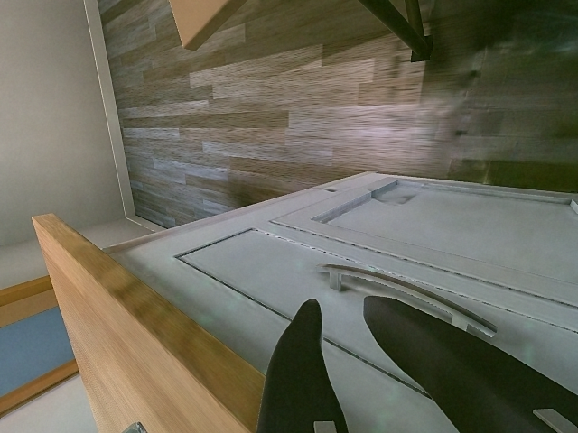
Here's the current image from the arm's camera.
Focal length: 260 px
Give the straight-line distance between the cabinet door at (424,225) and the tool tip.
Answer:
37.1 centimetres.
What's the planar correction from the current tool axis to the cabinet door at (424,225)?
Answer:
21.3 centimetres right and 2.2 centimetres up.
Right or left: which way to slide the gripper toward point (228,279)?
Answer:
Left.
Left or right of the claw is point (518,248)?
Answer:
Right.
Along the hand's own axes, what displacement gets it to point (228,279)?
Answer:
8.8 centimetres left, 1.7 centimetres down and 12.3 centimetres forward.
